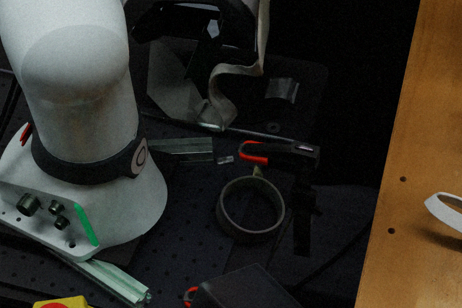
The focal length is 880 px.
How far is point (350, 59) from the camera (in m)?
1.796
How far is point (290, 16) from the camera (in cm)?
171.0
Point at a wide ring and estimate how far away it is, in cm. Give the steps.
Location: (240, 232)
Edge pixels: (227, 183), (272, 235)
Size in the image = √((272 − 227)² + (235 − 183)²) = 69 px
Real size ≈ 8.4 cm
Distance = focal length × real size ÷ size in the image = 880 × 8.4 ÷ 69 = 107.1 cm
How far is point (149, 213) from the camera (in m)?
1.038
